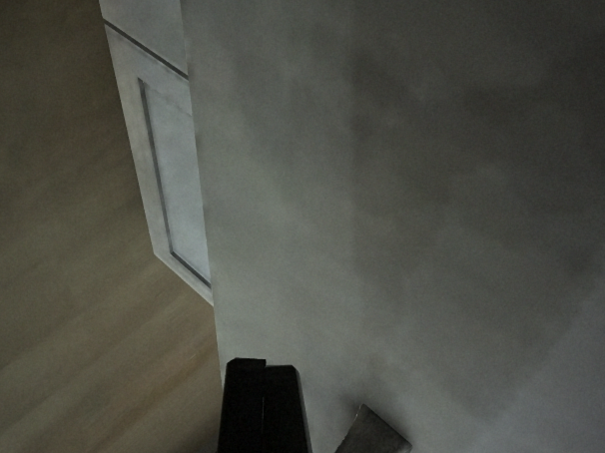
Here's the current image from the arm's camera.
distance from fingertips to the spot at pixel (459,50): 7.2 centimeters.
